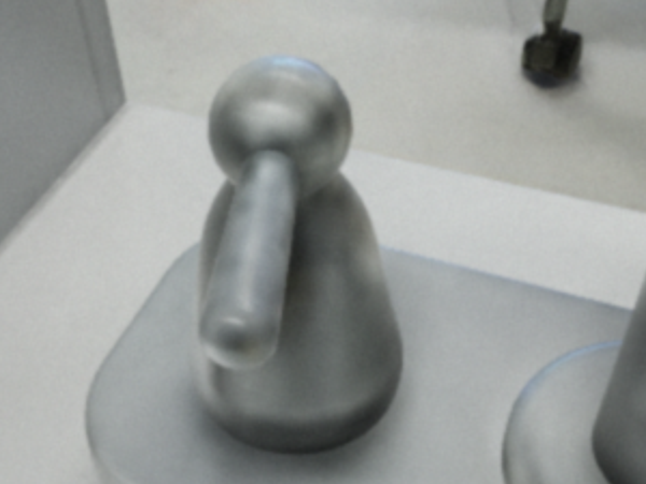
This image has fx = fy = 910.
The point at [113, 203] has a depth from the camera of 18.5 cm.
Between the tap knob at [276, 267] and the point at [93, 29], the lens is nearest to the tap knob at [276, 267].
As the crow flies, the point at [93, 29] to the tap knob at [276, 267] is 12.3 cm.
